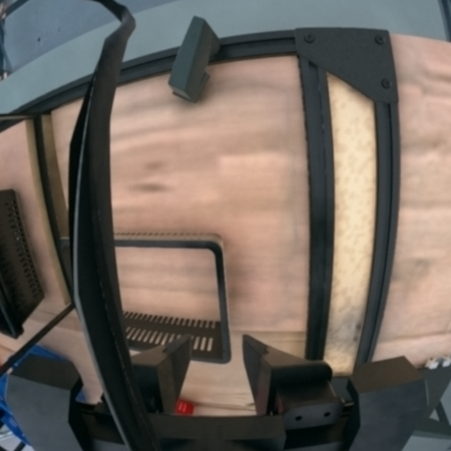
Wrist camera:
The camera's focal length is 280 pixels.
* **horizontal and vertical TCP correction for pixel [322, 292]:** 0.09 m right, 0.01 m up.
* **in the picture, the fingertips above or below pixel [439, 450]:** Above.
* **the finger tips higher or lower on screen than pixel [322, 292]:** Lower.
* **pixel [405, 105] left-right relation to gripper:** Right.
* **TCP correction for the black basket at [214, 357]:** 0.00 m left, 0.05 m down.
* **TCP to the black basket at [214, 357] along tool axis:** 0.04 m.
